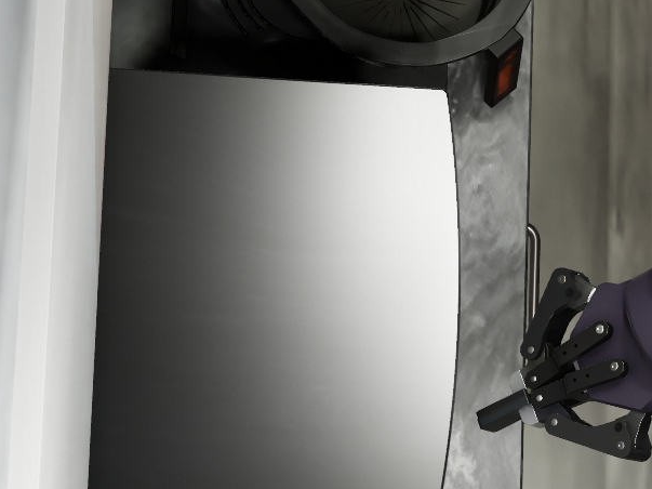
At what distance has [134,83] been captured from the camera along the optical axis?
2530 mm

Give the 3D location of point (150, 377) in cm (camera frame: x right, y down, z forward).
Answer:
(-10.6, 8.0, 246.6)

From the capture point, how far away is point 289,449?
245.3cm

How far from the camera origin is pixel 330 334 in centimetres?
248.0

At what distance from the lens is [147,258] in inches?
98.11

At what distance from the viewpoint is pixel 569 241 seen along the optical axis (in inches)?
150.22

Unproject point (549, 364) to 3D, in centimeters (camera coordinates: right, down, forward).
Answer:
(13.5, 7.2, 246.9)

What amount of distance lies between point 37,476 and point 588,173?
7.702 feet

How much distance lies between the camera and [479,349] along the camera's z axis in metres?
2.92

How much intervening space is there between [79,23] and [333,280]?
2.336 ft

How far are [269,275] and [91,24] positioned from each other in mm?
505

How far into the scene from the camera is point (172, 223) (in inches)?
98.44

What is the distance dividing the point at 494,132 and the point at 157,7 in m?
0.29

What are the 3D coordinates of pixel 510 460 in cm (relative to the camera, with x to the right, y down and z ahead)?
(13.0, 15.2, 289.0)

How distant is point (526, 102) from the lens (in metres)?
2.98

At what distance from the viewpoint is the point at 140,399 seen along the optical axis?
2460mm
